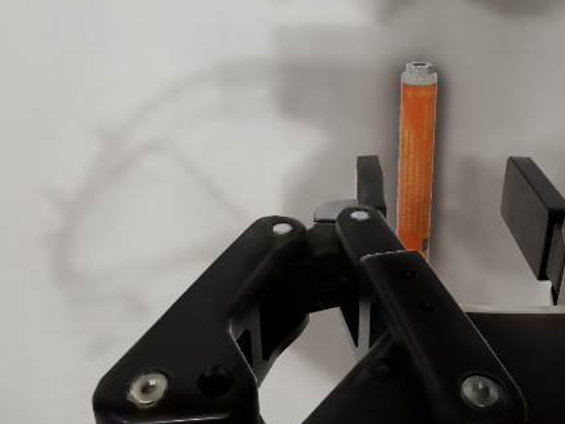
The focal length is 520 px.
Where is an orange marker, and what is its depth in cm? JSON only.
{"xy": [410, 146], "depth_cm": 23.5}
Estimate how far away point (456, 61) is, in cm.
23.8
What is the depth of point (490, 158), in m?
0.254
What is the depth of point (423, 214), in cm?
24.7
